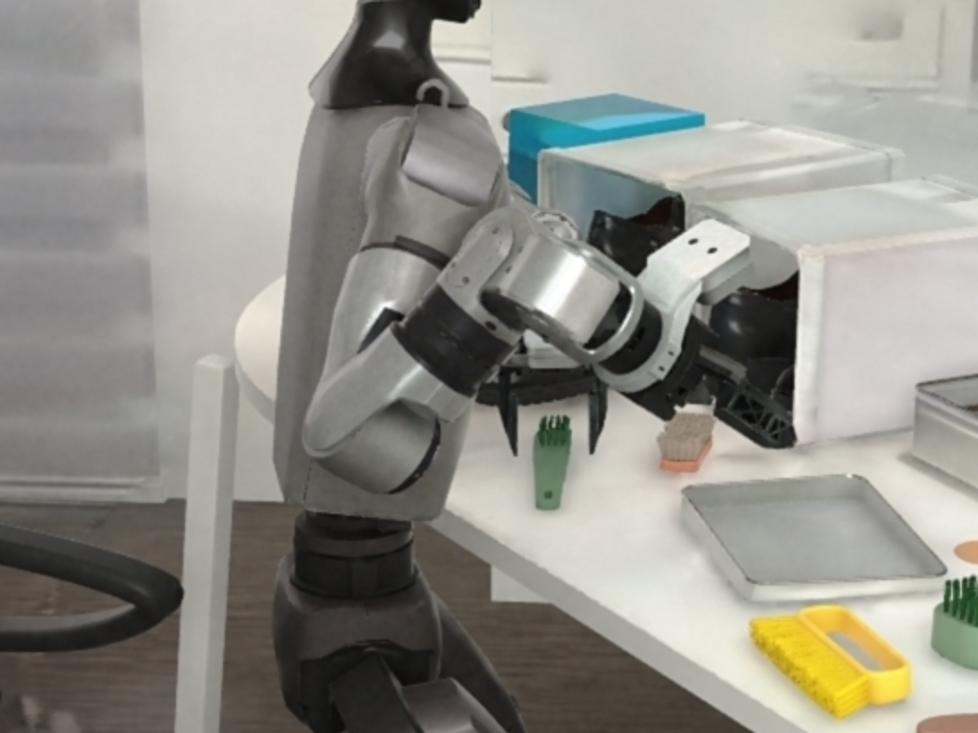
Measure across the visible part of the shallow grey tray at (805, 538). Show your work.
Real size ≈ 16.7 cm
Opposite edges: (702, 546), (913, 531)
Apparent size = √((913 − 702)² + (546 − 531)²) = 212 px
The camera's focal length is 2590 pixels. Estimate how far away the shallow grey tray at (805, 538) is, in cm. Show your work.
Distance = focal length × real size ÷ apparent size = 2590 × 16.7 ÷ 212 = 204.0 cm
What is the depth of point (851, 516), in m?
2.108
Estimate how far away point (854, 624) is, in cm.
183.3
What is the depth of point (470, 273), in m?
1.527
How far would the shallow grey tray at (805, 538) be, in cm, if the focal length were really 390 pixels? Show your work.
Distance = focal length × real size ÷ apparent size = 390 × 16.7 ÷ 212 = 30.7 cm
